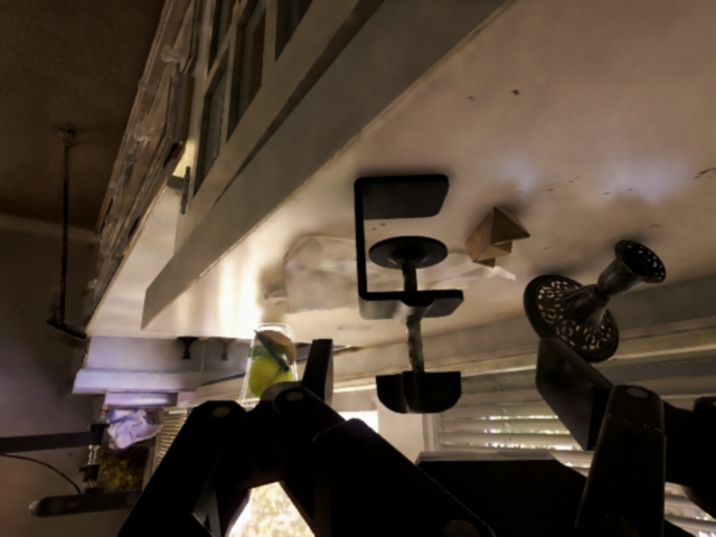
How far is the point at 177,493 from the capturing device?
0.263 feet

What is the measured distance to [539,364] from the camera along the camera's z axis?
15.6cm

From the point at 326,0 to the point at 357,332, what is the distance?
0.49 meters

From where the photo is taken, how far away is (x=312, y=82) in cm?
29.8

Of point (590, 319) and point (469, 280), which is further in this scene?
point (469, 280)

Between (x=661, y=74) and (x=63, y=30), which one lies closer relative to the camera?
(x=661, y=74)

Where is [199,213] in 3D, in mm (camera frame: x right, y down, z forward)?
(-196, -68, 517)

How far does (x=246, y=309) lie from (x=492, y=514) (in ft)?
1.51

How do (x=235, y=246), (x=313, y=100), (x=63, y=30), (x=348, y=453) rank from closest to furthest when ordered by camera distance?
(x=348, y=453) → (x=313, y=100) → (x=235, y=246) → (x=63, y=30)

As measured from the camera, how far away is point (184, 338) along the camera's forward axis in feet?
5.84

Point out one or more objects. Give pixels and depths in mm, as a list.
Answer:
- dark metal candlestick [595,302]: 354 mm
- thin black pole [54,322]: 1560 mm
- white crumpled paper [321,266]: 324 mm
- brown block [497,225]: 270 mm

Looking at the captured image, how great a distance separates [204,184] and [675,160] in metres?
0.47

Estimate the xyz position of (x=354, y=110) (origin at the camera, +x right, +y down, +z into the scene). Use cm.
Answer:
(-0.2, -7.8, 20.6)

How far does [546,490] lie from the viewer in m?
0.08

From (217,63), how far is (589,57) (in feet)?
1.82

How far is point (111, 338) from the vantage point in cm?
169.7

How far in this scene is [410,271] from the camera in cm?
23.2

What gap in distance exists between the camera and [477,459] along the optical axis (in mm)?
93
